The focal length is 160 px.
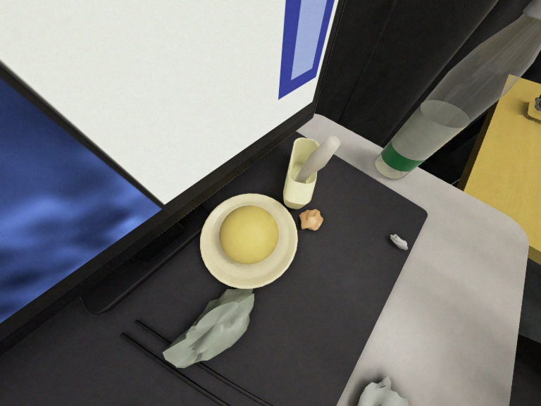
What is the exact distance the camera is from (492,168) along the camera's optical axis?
1.292 feet

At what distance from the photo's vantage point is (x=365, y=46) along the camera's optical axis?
0.51 m

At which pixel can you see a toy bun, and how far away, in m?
[239, 240], 0.177 m

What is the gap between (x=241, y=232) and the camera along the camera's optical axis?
17.9 cm

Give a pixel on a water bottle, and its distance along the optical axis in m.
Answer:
[454, 96], 0.187 m

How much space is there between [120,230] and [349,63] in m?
0.72

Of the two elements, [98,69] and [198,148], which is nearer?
[98,69]

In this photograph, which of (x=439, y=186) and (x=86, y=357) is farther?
(x=439, y=186)

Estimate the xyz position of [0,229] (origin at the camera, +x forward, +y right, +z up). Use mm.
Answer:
(76, -126, -12)

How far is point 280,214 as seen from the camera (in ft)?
0.79

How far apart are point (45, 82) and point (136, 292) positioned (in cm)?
22.6

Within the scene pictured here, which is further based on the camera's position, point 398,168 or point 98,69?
point 398,168

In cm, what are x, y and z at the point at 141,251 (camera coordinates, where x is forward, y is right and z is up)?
(19.0, -15.0, -5.7)

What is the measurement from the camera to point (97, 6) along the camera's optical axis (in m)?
0.06

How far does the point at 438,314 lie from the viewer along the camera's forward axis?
206 millimetres

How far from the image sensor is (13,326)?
0.355 feet

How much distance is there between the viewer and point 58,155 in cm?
7.5

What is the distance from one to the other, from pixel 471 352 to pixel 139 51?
15.58 inches

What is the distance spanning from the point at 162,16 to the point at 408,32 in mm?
815
